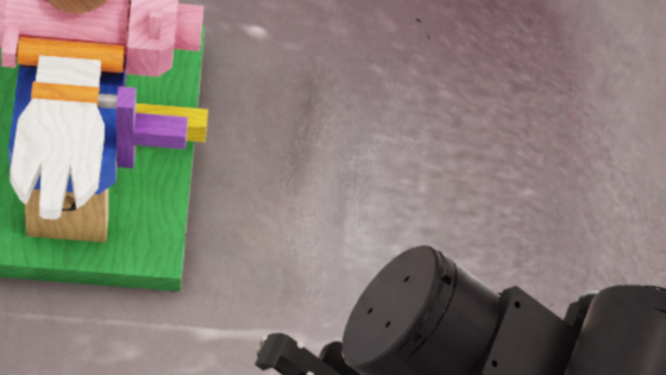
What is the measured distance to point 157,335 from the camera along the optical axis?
169.6 centimetres

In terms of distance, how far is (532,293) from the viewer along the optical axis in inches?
67.83

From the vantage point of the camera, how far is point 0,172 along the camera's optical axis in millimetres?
1723

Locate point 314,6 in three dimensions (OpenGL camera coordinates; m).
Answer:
(-0.011, 0.106, -1.809)

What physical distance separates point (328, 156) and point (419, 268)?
0.443 metres

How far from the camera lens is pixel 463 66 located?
1.795 meters

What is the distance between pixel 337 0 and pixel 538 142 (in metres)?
0.148

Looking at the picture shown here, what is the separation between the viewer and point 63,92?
5.175 ft

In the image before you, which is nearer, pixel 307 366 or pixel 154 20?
pixel 307 366

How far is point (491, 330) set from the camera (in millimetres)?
1309

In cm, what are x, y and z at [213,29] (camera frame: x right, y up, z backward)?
(-7.0, 9.2, -179.7)

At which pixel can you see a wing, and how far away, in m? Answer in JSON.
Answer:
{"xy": [69, 113], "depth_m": 1.572}

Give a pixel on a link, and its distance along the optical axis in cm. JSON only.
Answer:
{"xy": [158, 129], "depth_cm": 160.2}

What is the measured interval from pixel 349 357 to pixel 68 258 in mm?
404

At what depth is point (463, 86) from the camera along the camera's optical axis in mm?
1788

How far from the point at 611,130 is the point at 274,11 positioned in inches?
8.23

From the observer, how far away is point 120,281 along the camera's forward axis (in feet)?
5.585

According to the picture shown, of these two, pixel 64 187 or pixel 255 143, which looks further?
pixel 255 143

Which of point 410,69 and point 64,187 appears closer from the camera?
point 64,187
